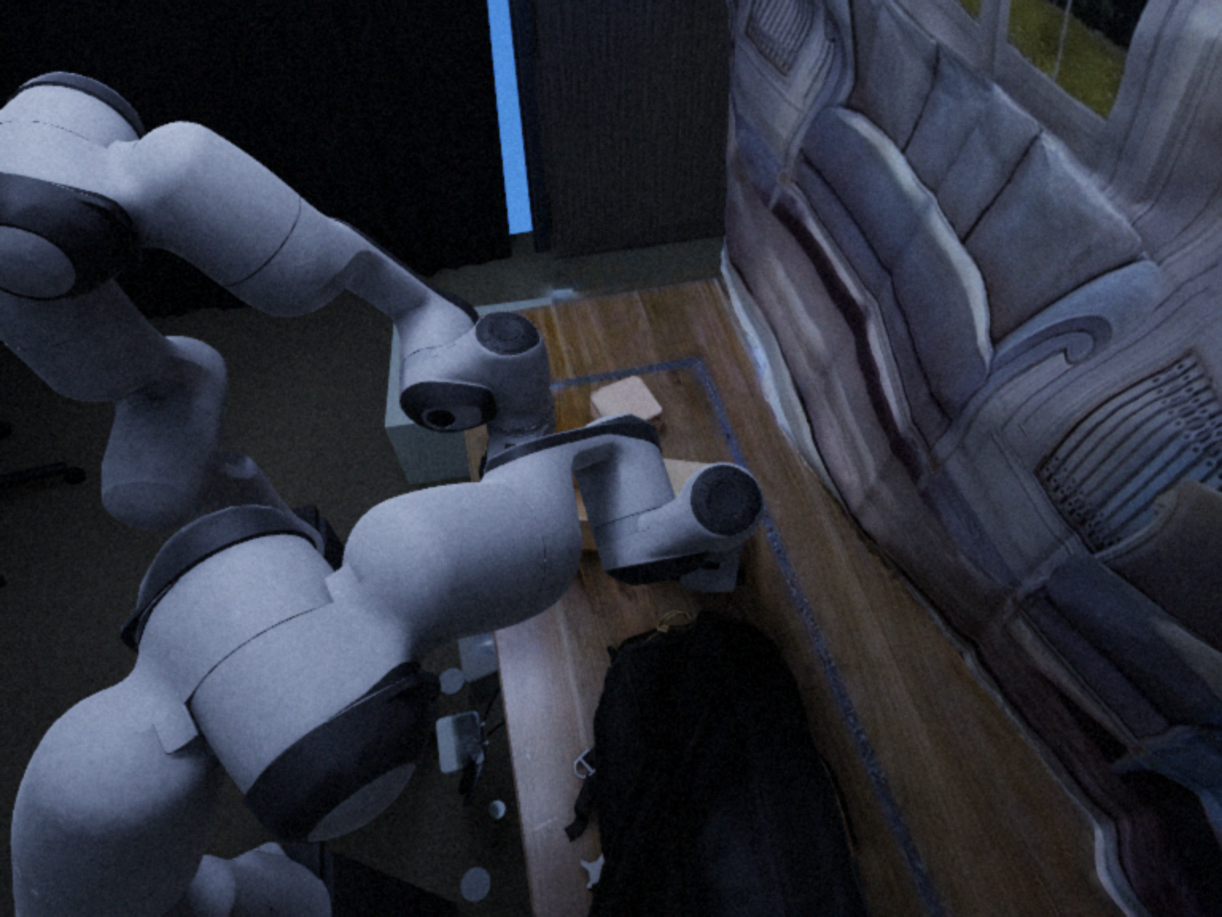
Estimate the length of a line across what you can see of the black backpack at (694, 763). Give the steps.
True span: about 32.6 cm
Edge pixels: (574, 763), (828, 763)
Span in the image = 828 - 574 = 254 px
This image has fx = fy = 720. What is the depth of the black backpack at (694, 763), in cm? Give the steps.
Depth = focal length * true span / span in the image = 720 * 32.6 / 254 = 92.4 cm
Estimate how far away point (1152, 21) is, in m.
0.582
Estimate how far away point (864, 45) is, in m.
1.025
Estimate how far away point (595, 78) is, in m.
2.419
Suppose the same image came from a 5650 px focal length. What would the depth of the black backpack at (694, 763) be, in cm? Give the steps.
Depth = focal length * true span / span in the image = 5650 * 32.6 / 254 = 725.2 cm
